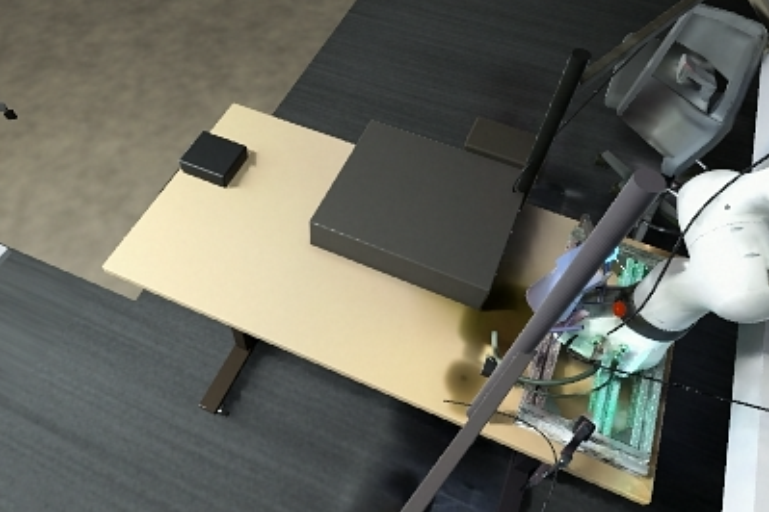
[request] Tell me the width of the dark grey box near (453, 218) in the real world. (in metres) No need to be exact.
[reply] Somewhere near 0.4 metres.
